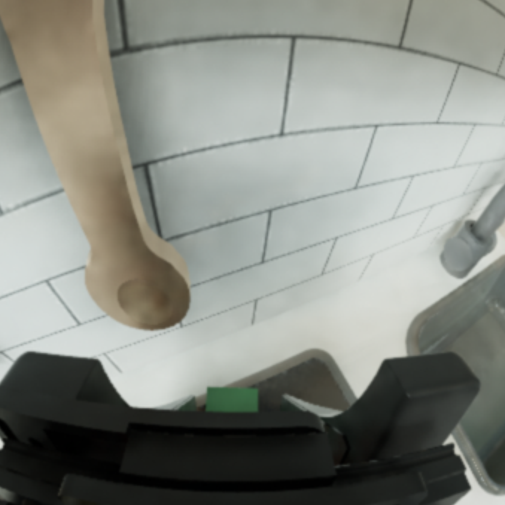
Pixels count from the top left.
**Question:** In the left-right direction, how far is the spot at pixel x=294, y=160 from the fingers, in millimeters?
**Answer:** 22 millimeters right.

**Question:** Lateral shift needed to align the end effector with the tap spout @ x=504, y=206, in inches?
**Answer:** 8.5 inches right.

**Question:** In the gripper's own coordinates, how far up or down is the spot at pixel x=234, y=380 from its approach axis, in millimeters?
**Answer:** 23 millimeters down.

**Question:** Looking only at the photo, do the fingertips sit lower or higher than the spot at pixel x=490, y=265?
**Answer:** Lower.

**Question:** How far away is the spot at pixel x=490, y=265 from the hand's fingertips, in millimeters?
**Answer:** 297 millimeters.

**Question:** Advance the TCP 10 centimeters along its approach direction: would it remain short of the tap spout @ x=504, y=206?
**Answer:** No.

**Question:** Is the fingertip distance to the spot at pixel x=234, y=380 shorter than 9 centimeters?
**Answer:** Yes.

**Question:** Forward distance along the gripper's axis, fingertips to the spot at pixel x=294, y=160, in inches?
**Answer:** 0.6 inches.

